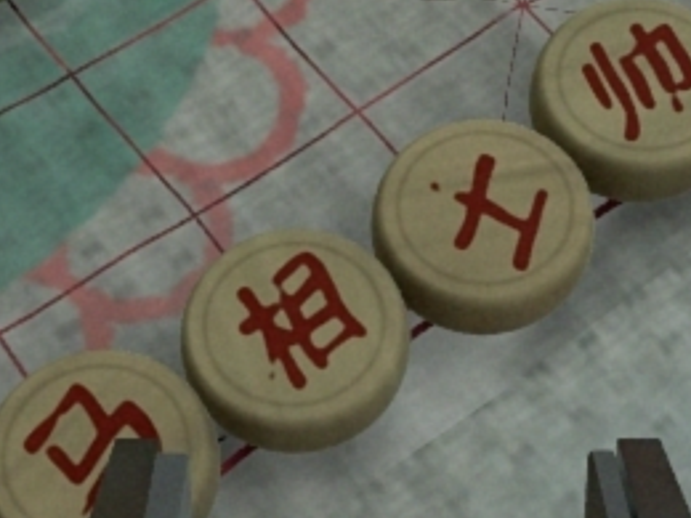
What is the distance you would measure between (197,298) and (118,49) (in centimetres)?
4.9

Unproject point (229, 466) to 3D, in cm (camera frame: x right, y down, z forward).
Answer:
(-1.4, 2.6, 20.2)

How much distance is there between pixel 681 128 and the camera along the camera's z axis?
0.211 metres

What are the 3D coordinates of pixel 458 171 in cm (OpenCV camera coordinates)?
(1.4, -1.1, 20.9)

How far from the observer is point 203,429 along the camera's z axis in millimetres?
194

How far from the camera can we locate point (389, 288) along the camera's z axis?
7.93 inches

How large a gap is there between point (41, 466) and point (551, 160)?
75 mm

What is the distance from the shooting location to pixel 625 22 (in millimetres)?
219

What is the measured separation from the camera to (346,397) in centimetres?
19.5

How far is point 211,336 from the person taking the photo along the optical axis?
0.199 metres

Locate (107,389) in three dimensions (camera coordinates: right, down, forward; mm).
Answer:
(-29, 16, 196)

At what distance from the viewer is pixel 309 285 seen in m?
0.202

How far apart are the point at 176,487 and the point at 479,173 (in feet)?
0.246

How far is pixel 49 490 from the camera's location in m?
0.190

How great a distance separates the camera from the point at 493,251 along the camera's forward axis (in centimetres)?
20.3
